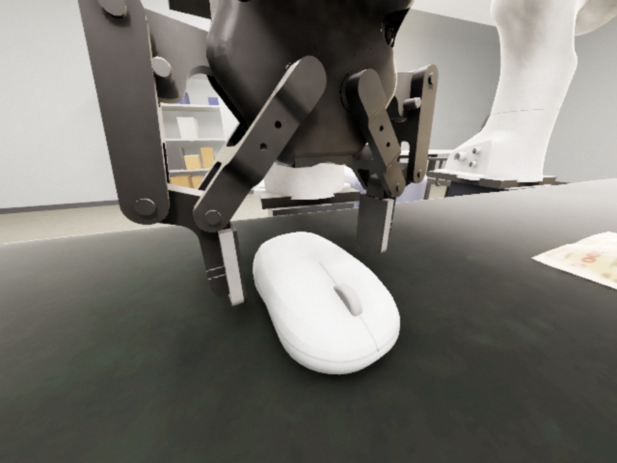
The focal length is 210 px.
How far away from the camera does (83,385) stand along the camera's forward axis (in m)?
0.085

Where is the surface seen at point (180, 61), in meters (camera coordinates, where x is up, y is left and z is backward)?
(0.051, 0.038, -0.062)

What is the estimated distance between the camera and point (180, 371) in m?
0.089

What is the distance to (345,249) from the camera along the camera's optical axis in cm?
19.2

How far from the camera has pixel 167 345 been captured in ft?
0.332

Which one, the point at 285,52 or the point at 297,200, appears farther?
the point at 297,200

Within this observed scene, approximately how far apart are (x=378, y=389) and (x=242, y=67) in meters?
0.125

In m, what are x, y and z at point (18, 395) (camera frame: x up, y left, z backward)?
(-0.065, 0.115, -0.082)

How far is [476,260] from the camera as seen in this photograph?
170 millimetres

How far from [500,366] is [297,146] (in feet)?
0.419

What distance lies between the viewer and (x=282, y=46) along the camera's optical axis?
0.224ft

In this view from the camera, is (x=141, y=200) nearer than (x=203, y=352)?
Yes

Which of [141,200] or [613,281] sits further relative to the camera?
[613,281]

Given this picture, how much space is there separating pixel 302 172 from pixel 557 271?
0.287 meters

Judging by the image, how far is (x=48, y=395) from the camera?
0.267 feet

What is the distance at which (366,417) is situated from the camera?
7.3cm

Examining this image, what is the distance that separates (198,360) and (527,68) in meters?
0.679
